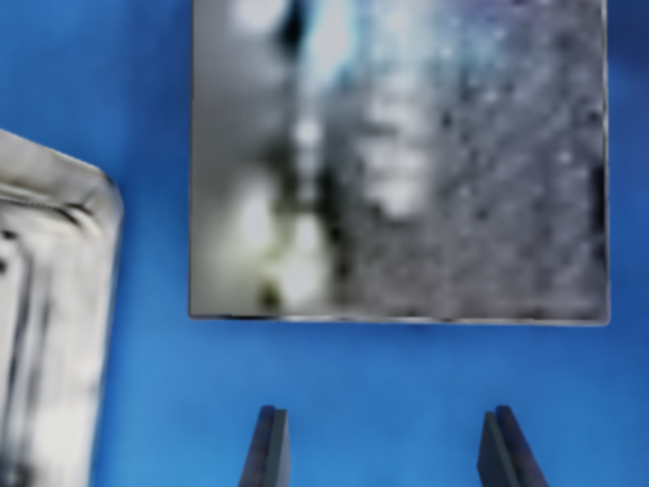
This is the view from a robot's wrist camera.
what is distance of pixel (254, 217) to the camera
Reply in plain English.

In this image, the depth of pixel (254, 217) is roughly 13.0 cm.

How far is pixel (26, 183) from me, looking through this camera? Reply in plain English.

Seen from the camera, pixel (26, 183) lies at a depth of 15.1 cm.

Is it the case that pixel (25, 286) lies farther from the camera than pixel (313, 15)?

yes

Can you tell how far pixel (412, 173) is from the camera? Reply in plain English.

Pixel (412, 173) lies at roughly 12.4 cm from the camera.

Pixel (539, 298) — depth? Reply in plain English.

Along the camera's viewing axis, pixel (539, 298) is 11.6 cm out.

